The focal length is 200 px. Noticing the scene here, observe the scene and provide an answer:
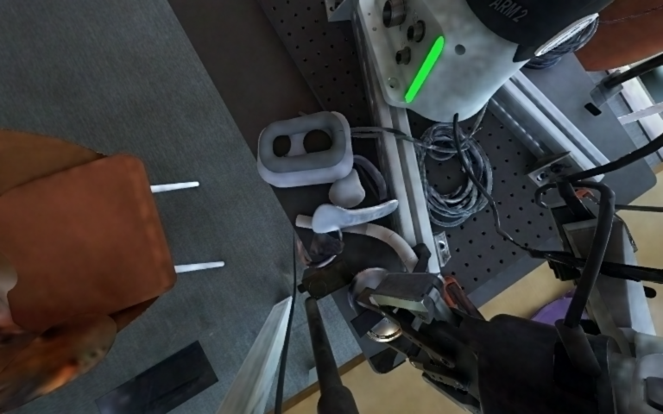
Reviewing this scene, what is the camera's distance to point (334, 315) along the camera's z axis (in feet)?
3.616

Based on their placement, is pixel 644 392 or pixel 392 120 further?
pixel 392 120

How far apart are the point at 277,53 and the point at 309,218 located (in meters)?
0.284

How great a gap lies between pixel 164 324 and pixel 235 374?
1.509 feet

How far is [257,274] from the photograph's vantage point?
1.090 m

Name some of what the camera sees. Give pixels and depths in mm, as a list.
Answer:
- metal bracket [441, 238]: 294 mm
- grey cable coil [442, 127]: 298 mm
- headset [316, 140]: 232 mm
- aluminium bar [520, 92]: 283 mm

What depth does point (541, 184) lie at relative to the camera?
1.031ft

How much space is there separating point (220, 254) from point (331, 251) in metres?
1.063

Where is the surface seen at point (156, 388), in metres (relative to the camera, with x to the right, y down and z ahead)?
(-0.902, 0.937, 1.011)

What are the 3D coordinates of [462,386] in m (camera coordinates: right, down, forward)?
(0.100, 0.137, 0.149)

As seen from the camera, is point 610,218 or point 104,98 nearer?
point 610,218

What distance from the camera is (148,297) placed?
63.4 centimetres

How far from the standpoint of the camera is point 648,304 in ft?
1.449

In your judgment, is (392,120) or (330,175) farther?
(392,120)

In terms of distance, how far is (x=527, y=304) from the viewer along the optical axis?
0.422 m

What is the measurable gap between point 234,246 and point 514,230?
115.7 cm

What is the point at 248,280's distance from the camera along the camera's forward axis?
108.4 centimetres

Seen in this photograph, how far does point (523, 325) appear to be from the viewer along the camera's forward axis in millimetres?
123
